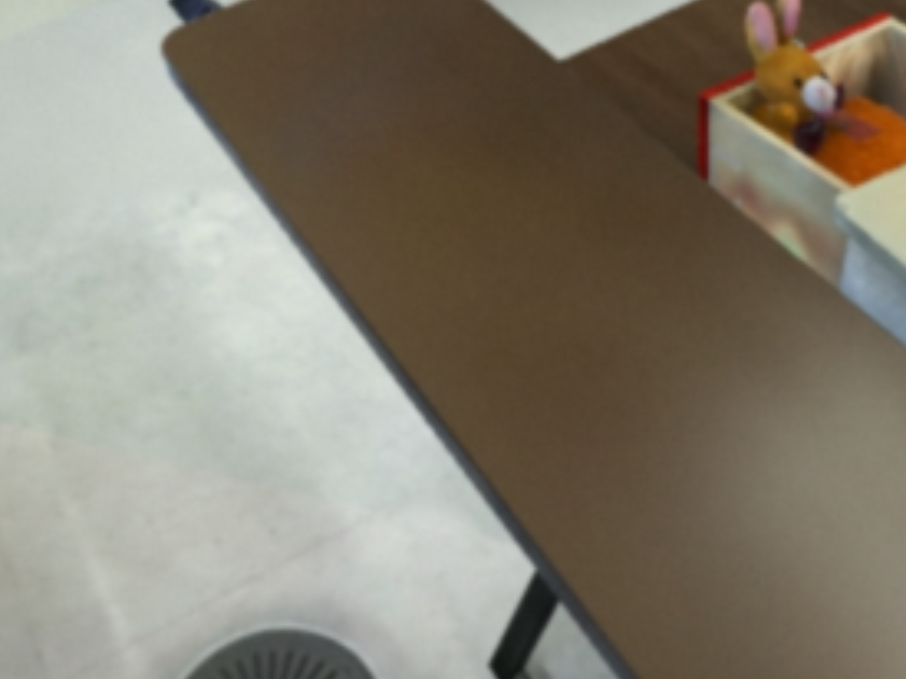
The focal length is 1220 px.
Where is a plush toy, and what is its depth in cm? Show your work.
Location: (821, 107)
Opposite edges: (749, 7), (823, 138)
Size in pixels = sqrt((823 - 749)^2 + (138 - 7)^2) = 150 px
Real size: about 7.1 cm
Depth = focal length * real size / size in pixels = 1220 * 7.1 / 150 = 57.7 cm
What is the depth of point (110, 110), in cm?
198.3
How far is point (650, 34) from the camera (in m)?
0.773
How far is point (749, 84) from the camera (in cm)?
58.4
